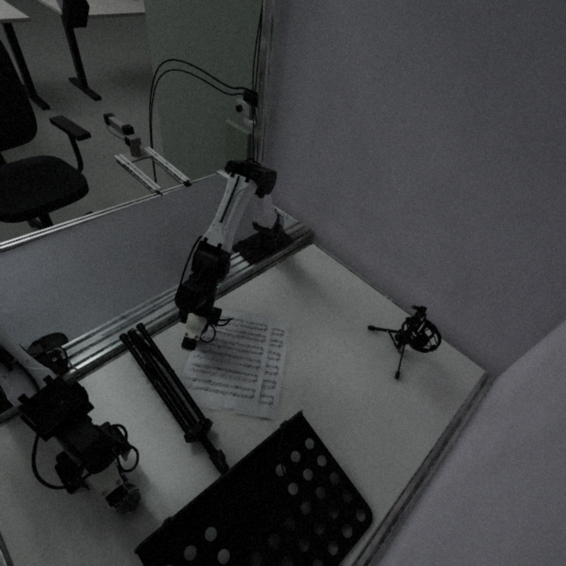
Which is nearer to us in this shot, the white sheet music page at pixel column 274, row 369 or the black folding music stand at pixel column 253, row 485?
the black folding music stand
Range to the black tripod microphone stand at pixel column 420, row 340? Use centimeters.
84.4 centimetres
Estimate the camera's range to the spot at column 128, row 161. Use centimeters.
155.4 centimetres
